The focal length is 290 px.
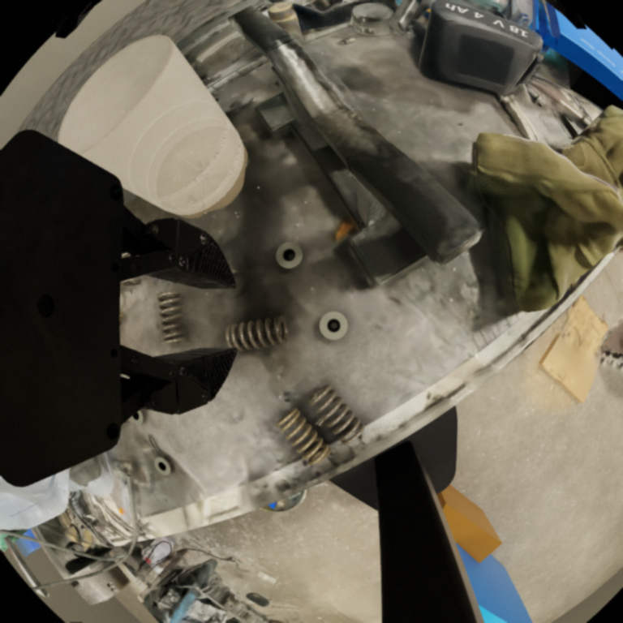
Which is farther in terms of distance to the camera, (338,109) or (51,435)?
(338,109)

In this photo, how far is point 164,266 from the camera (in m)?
0.113

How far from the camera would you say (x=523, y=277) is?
209 millimetres

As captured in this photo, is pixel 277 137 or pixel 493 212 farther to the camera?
pixel 277 137

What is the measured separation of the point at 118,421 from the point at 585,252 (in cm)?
36.3

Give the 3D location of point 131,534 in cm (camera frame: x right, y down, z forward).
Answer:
(-28.3, 35.1, 29.6)

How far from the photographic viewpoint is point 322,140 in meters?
0.253

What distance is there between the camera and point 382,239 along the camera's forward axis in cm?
24.0

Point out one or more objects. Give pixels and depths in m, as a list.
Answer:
- translucent plastic container (125, 100): 0.177 m
- cordless impact wrench (466, 36): 0.159 m
- valve spring (235, 328): 0.268 m
- long dark grey bar (379, 174): 0.136 m
- olive green rag (566, 213): 0.176 m

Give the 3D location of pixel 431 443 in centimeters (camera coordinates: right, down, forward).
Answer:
(43.3, 47.4, 90.8)

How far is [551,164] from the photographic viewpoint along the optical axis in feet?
0.517

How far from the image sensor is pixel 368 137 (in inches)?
5.84

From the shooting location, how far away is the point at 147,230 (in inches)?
4.05

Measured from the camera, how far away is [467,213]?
0.379 ft

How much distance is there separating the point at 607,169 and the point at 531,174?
0.399ft

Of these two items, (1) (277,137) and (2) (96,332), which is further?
(1) (277,137)

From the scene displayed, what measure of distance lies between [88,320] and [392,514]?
0.752 meters

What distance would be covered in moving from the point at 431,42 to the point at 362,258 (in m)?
0.252
